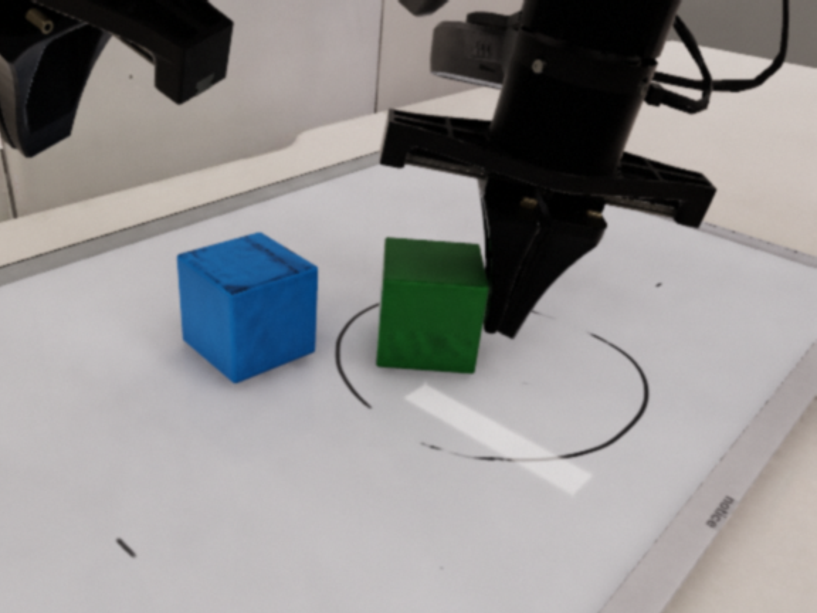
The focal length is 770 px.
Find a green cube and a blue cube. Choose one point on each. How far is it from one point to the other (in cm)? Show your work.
Green cube: pixel (426, 331), depth ≈ 36.2 cm
Blue cube: pixel (220, 291), depth ≈ 33.6 cm
Gap in the image plane ≈ 9.3 cm
Depth gap = 36.2 − 33.6 = 2.6 cm
Distance = √(gap in the image plane² + depth gap²) = √(9.3² + 2.6²) = 9.7 cm
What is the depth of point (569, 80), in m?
0.293
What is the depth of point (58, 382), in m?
0.351
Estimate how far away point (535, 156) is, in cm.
31.1
